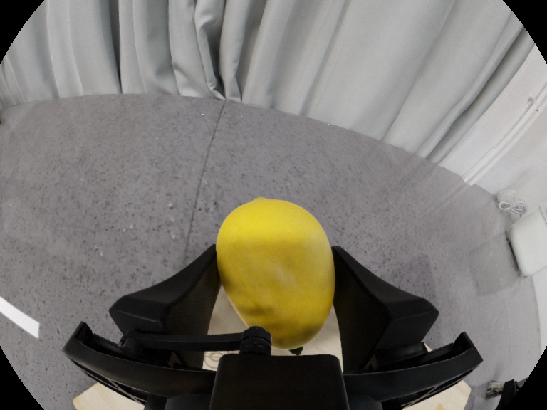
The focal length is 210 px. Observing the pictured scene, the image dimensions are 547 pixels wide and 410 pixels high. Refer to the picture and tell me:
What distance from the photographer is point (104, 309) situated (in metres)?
0.12

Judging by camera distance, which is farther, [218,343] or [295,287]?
[295,287]

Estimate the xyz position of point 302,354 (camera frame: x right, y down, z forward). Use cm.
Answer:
(2.2, 11.6, 13.6)

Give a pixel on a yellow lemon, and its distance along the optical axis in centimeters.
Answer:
(271, 260), 8.7 centimeters

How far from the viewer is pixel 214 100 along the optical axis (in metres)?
0.31

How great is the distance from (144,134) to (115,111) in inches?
3.78

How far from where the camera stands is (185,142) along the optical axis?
0.25 meters

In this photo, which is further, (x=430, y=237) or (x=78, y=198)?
(x=430, y=237)

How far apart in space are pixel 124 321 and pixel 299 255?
0.07 meters

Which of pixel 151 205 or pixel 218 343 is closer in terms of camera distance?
pixel 218 343

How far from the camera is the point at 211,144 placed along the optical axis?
25.5cm

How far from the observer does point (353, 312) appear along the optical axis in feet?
0.25

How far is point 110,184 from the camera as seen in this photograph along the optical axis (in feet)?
0.62

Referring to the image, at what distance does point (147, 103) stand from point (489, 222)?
34.51 inches

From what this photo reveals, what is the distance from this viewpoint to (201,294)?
0.273 ft

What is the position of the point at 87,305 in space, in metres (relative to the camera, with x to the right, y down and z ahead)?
(-0.164, 0.089, 0.120)

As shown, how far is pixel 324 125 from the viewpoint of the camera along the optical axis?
13.67 inches

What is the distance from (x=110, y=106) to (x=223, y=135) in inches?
8.49
